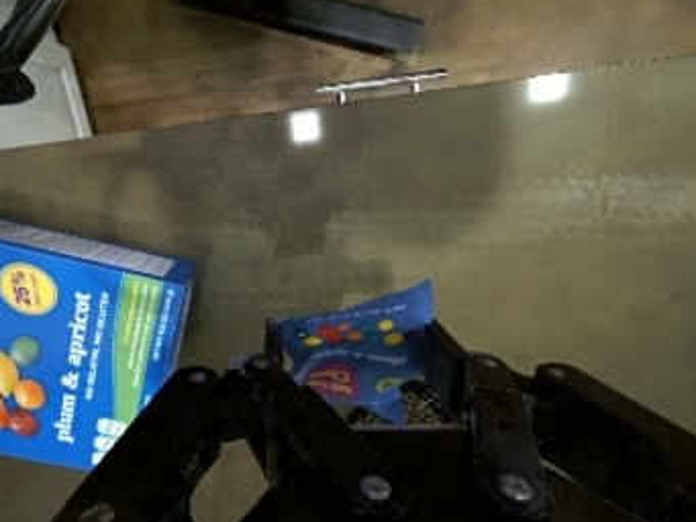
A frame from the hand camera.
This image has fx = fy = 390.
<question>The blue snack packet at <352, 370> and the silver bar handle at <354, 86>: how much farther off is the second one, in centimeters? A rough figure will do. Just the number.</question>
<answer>23</answer>
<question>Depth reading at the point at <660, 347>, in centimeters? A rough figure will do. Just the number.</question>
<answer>40</answer>
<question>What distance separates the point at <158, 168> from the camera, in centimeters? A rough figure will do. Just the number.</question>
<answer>27</answer>
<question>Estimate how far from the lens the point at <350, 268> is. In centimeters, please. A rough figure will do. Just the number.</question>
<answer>32</answer>
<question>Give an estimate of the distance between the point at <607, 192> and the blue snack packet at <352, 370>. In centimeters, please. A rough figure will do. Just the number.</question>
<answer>29</answer>
